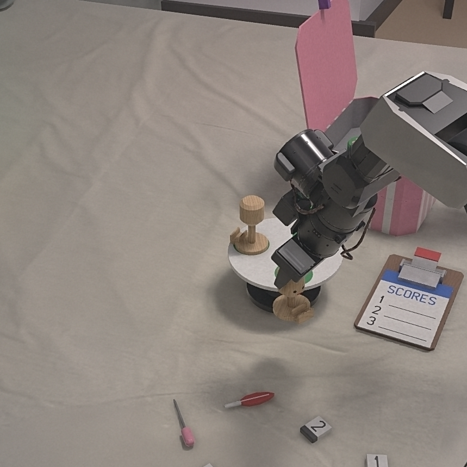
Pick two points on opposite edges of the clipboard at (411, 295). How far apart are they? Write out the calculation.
Real span ≈ 12.7 cm
Endpoints: (375, 281), (450, 311)
Span in the image = √((450 − 375)² + (311 − 281)²) = 81 px
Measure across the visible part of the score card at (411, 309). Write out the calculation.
Real span ≈ 11.2 cm
Endpoints: (371, 297), (441, 318)
Span in the image = √((441 − 371)² + (318 − 297)²) = 73 px
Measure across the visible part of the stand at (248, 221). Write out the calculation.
Real span ≈ 9.4 cm
Endpoints: (248, 195), (248, 254)
Span in the image = 254 − 195 = 59 px
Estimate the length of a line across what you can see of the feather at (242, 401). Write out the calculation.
Real span ≈ 7.3 cm
Endpoints: (224, 405), (274, 395)
Span in the image = √((274 − 224)² + (405 − 395)²) = 51 px
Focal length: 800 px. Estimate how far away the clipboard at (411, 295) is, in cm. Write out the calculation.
Depth = focal length × real span ÷ span in the image = 800 × 12.7 ÷ 81 = 125.4 cm
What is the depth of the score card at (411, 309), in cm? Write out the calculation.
Depth = focal length × real span ÷ span in the image = 800 × 11.2 ÷ 73 = 122.7 cm
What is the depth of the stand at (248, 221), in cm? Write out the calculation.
Depth = focal length × real span ÷ span in the image = 800 × 9.4 ÷ 59 = 127.5 cm
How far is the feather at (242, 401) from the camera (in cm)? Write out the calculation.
Depth = focal length × real span ÷ span in the image = 800 × 7.3 ÷ 51 = 114.5 cm
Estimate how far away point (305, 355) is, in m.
1.191
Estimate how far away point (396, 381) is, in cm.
114.6
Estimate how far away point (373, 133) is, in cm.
74.3
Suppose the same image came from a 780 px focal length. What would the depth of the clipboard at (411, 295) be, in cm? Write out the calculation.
Depth = focal length × real span ÷ span in the image = 780 × 12.7 ÷ 81 = 122.3 cm
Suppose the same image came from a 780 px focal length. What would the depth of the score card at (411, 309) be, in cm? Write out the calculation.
Depth = focal length × real span ÷ span in the image = 780 × 11.2 ÷ 73 = 119.7 cm
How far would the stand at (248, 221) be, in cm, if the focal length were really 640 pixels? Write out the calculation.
Depth = focal length × real span ÷ span in the image = 640 × 9.4 ÷ 59 = 102.0 cm
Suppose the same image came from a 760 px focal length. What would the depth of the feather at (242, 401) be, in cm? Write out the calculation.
Depth = focal length × real span ÷ span in the image = 760 × 7.3 ÷ 51 = 108.8 cm
